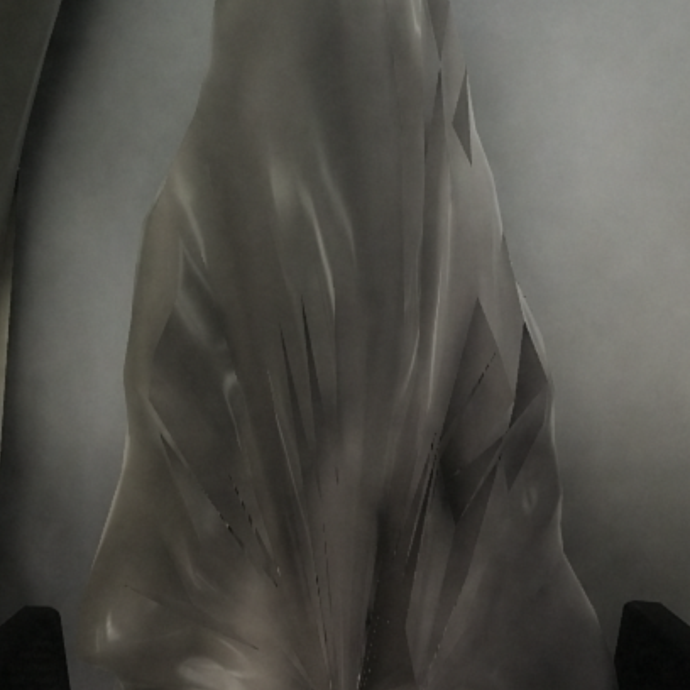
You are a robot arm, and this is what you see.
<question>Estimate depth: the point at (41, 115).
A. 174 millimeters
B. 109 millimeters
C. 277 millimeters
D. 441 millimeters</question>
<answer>B.</answer>
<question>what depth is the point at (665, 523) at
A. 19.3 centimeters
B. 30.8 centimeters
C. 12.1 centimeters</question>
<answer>C.</answer>
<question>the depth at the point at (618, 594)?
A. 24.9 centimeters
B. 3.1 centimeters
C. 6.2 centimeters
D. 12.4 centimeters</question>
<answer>D.</answer>
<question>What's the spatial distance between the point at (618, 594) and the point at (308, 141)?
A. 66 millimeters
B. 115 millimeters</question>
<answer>B.</answer>
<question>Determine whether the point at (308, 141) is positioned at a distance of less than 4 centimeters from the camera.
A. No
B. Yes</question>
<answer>A.</answer>
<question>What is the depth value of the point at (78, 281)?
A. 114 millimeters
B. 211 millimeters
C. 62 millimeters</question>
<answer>A.</answer>
